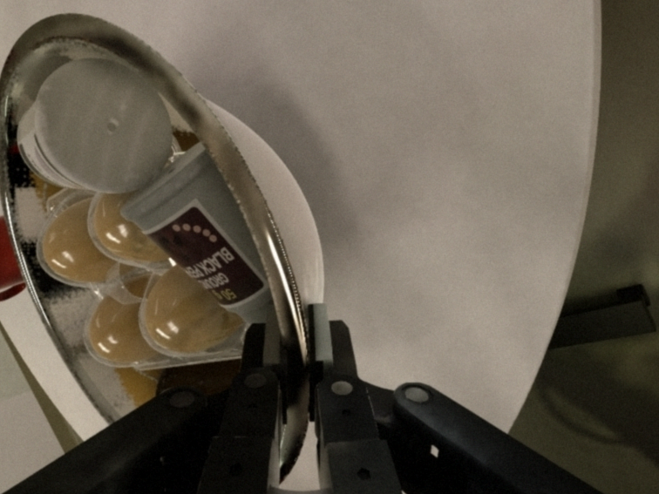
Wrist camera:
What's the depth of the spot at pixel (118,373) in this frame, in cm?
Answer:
Maybe 23.6 cm.
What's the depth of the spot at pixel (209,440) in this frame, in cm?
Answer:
Maybe 9.9 cm.
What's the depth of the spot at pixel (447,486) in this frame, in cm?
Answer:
Maybe 9.5 cm.
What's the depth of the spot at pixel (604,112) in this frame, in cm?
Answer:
Maybe 78.1 cm.
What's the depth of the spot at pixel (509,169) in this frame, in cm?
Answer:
Maybe 19.1 cm.
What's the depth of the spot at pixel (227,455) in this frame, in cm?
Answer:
Maybe 8.1 cm.
